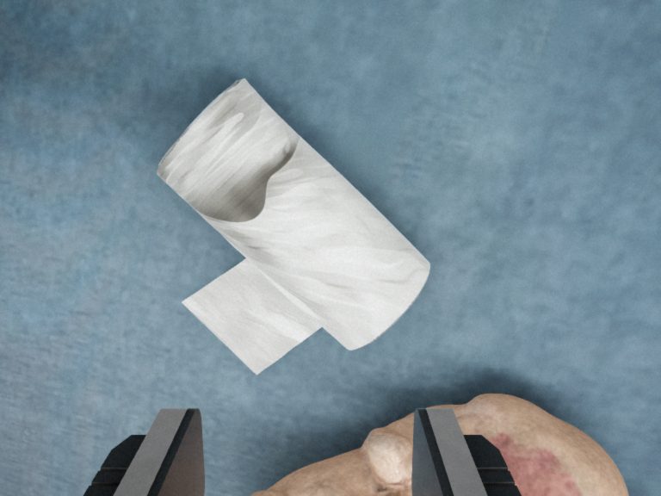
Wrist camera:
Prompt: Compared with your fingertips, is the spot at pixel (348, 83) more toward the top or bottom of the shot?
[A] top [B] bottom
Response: A

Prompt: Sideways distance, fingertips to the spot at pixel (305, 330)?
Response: left: 0.4 inches

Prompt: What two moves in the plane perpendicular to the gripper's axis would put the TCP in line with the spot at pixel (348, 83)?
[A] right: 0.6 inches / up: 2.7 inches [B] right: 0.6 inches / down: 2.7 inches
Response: A

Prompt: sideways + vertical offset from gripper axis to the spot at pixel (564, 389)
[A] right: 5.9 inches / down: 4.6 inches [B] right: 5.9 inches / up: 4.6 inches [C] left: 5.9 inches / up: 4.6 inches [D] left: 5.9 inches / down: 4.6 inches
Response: A

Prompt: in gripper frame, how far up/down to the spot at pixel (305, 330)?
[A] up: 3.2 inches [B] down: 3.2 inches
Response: B

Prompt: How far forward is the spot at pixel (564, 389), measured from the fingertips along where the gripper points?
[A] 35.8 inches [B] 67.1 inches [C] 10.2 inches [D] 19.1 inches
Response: C

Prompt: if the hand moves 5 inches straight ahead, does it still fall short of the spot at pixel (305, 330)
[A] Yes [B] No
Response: A

